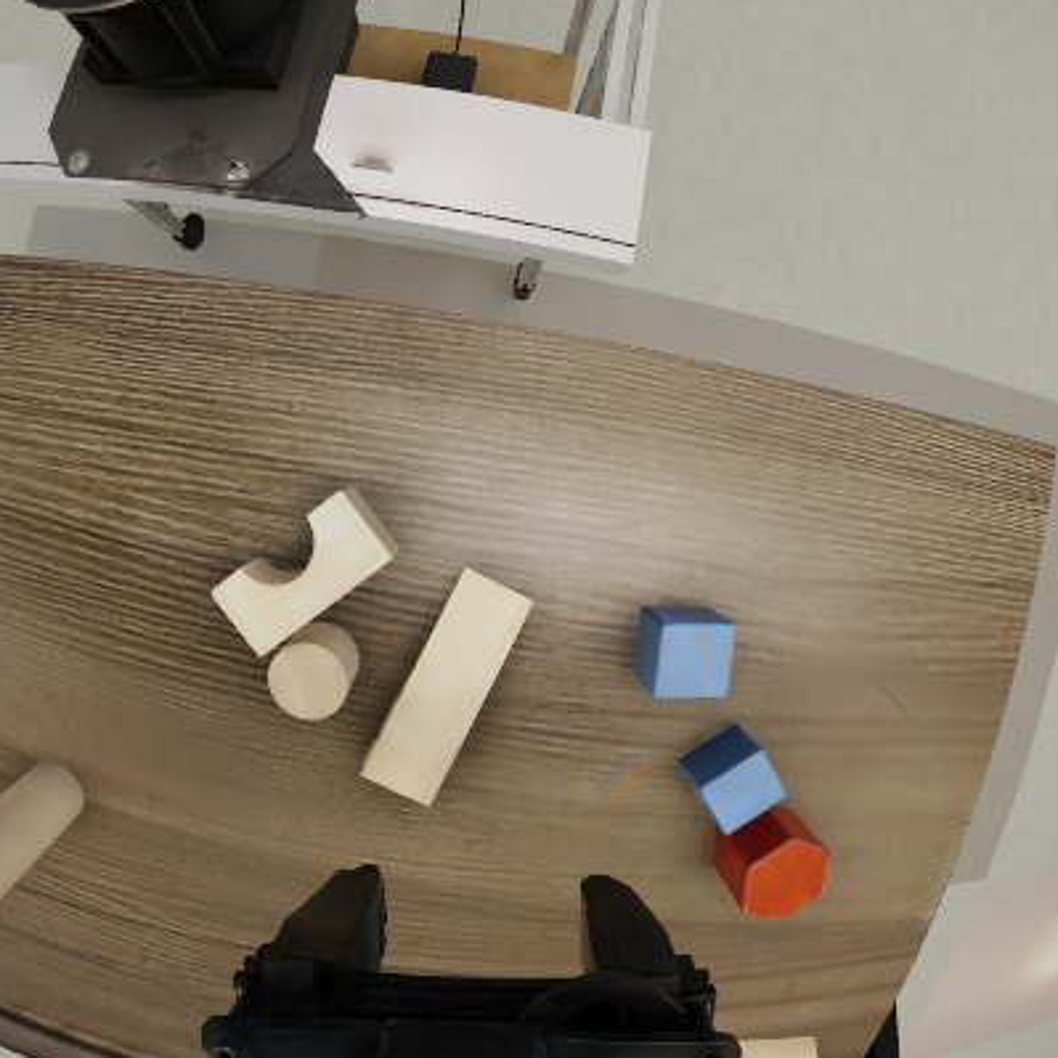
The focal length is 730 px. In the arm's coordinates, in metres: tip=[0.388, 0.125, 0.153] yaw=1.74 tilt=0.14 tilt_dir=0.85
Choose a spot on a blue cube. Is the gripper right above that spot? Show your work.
Blue cube: at (722, 778)
Where the gripper would land: (473, 751)
Offset right in the picture ≈ 0.093 m
Offset up in the picture ≈ -0.006 m
Picture right, in the arm's axes = (cos(yaw), sin(yaw)) = (cos(1.74), sin(1.74)) = (-0.168, 0.986)
Picture up, in the arm's axes = (-sin(yaw), cos(yaw)) = (-0.986, -0.168)
Move = offset right * picture right + offset up * picture up = 0.093 * (-0.168, 0.986) + (-0.006) * (-0.986, -0.168) = (-0.010, 0.093) m
Goal = tip + move = (0.388, 0.125) + (-0.010, 0.093) = (0.378, 0.218) m
Length of the move = sqrt((-0.010)^2 + 0.093^2) = 0.094 m
Lined up (within 0.02 m)? 0.094 >= 0.02, so no
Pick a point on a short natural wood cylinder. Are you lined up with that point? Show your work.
Short natural wood cylinder: at (327, 672)
Where the gripper would land: (473, 751)
Offset right in the picture ≈ -0.051 m
Offset up in the picture ≈ 0.042 m
Picture right, in the arm's axes = (cos(yaw), sin(yaw)) = (cos(1.74), sin(1.74)) = (-0.168, 0.986)
Picture up, in the arm's axes = (-sin(yaw), cos(yaw)) = (-0.986, -0.168)
Move = offset right * picture right + offset up * picture up = -0.051 * (-0.168, 0.986) + 0.042 * (-0.986, -0.168) = (-0.033, -0.057) m
Goal = tip + move = (0.388, 0.125) + (-0.033, -0.057) = (0.355, 0.068) m
Length of the move = sqrt((-0.033)^2 + (-0.057)^2) = 0.066 m
Lined up (within 0.02 m)? 0.066 >= 0.02, so no
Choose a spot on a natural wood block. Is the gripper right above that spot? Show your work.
Natural wood block: at (470, 650)
Where the gripper would land: (473, 751)
Offset right in the picture ≈ 0.000 m
Offset up in the picture ≈ 0.045 m
Picture right, in the arm's axes = (cos(yaw), sin(yaw)) = (cos(1.74), sin(1.74)) = (-0.168, 0.986)
Picture up, in the arm's axes = (-sin(yaw), cos(yaw)) = (-0.986, -0.168)
Move = offset right * picture right + offset up * picture up = 0.000 * (-0.168, 0.986) + 0.045 * (-0.986, -0.168) = (-0.044, -0.008) m
Goal = tip + move = (0.388, 0.125) + (-0.044, -0.008) = (0.344, 0.117) m
Length of the move = sqrt((-0.044)^2 + (-0.008)^2) = 0.045 m
Lined up (within 0.02 m)? 0.045 >= 0.02, so no
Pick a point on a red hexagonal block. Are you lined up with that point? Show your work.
Red hexagonal block: at (762, 873)
Where the gripper would land: (473, 751)
Offset right in the picture ≈ 0.110 m
Offset up in the picture ≈ -0.046 m
Picture right, in the arm's axes = (cos(yaw), sin(yaw)) = (cos(1.74), sin(1.74)) = (-0.168, 0.986)
Picture up, in the arm's axes = (-sin(yaw), cos(yaw)) = (-0.986, -0.168)
Move = offset right * picture right + offset up * picture up = 0.110 * (-0.168, 0.986) + (-0.046) * (-0.986, -0.168) = (0.027, 0.116) m
Goal = tip + move = (0.388, 0.125) + (0.027, 0.116) = (0.415, 0.241) m
Length of the move = sqrt(0.027^2 + 0.116^2) = 0.119 m
Lined up (within 0.02 m)? 0.119 >= 0.02, so no
